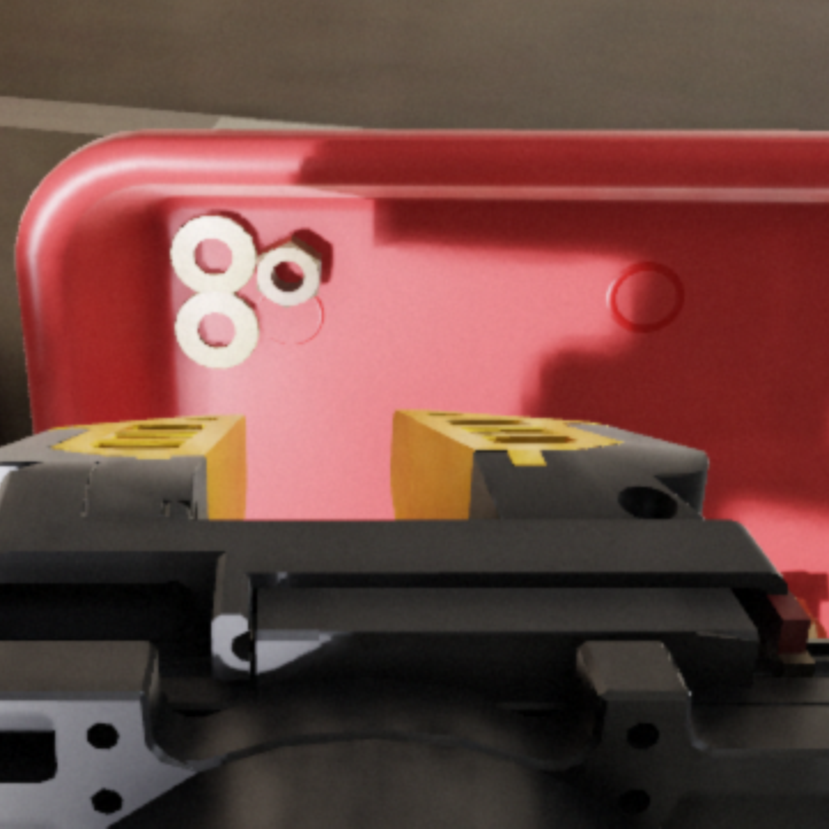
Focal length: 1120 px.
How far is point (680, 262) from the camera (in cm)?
23.5
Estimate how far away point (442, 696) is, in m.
0.087
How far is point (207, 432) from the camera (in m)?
0.148
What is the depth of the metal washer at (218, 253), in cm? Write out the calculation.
Physical size ≈ 1.9 cm
Edge pixels: (169, 253), (256, 253)
Apparent size = 256 - 169 = 87 px
Depth = focal length × physical size / apparent size = 1120 × 1.9 / 87 = 24.5 cm
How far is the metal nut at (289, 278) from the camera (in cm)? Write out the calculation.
Physical size ≈ 1.6 cm
Edge pixels: (289, 236), (289, 307)
Apparent size = 307 - 236 = 71 px
Depth = focal length × physical size / apparent size = 1120 × 1.6 / 71 = 25.2 cm
